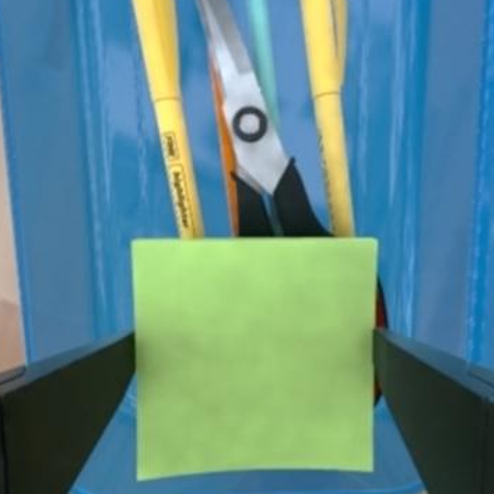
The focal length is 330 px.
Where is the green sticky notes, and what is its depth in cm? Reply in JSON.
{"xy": [219, 402], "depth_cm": 10.4}
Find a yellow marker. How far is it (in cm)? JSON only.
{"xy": [184, 175], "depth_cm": 12.1}
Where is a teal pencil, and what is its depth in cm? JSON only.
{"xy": [260, 66], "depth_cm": 11.9}
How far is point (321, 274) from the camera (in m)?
0.101
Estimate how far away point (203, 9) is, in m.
0.114
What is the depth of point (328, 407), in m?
0.105
